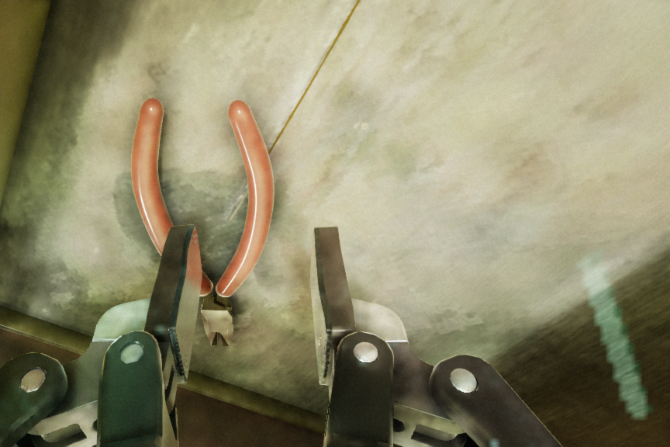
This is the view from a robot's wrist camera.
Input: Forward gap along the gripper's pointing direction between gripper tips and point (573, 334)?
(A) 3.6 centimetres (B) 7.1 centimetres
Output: (A)
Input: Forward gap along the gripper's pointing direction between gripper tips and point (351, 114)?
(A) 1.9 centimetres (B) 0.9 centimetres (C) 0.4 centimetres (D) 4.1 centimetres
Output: (D)
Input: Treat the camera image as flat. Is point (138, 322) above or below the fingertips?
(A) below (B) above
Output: (A)
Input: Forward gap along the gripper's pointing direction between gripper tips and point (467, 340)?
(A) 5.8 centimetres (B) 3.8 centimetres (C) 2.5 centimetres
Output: (B)
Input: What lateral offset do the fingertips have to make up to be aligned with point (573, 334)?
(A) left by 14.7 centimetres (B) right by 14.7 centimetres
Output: (B)
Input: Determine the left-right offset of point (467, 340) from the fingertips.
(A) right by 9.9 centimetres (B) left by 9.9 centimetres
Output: (A)
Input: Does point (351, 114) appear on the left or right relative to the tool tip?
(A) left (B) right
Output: (B)
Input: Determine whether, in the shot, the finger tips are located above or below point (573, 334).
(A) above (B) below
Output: (A)
